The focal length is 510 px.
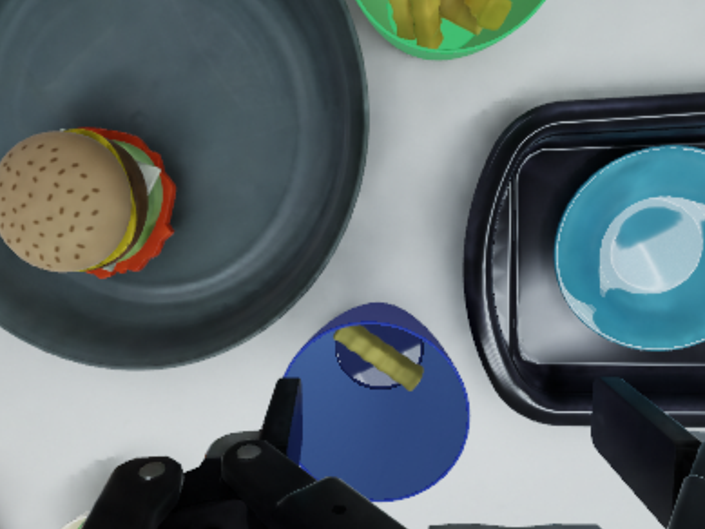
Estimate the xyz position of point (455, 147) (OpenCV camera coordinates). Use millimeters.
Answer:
(53, -61, 263)

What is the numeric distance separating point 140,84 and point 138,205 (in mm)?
74

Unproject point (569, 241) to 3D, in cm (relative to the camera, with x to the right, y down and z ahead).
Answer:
(10.6, -1.2, 25.5)

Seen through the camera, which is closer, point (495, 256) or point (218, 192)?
point (495, 256)

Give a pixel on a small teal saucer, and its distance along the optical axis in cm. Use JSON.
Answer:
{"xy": [653, 250], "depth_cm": 25.9}

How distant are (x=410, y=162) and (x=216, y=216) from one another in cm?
10.8

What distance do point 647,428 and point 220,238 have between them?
214mm

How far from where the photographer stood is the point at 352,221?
0.28 metres

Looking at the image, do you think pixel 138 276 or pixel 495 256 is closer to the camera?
pixel 495 256

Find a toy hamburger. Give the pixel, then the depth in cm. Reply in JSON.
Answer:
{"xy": [58, 185], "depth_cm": 21.4}

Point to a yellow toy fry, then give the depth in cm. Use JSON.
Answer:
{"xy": [426, 6], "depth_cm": 22.2}

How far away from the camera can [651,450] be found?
0.413 feet

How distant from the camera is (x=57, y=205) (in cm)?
21.5

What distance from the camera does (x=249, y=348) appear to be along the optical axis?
29.4 cm

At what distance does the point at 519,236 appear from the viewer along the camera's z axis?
26.7 cm

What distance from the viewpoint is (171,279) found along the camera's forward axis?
284mm

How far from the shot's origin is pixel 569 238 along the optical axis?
0.25 m

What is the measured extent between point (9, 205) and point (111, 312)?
0.09m

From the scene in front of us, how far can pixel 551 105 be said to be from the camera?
8.98 inches

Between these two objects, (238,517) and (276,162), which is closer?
(238,517)
